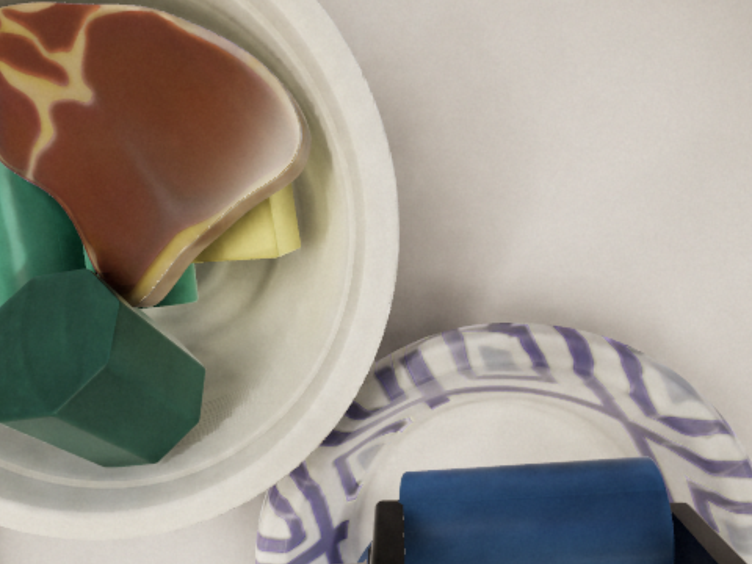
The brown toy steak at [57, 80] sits 158 mm from the gripper's fingertips.
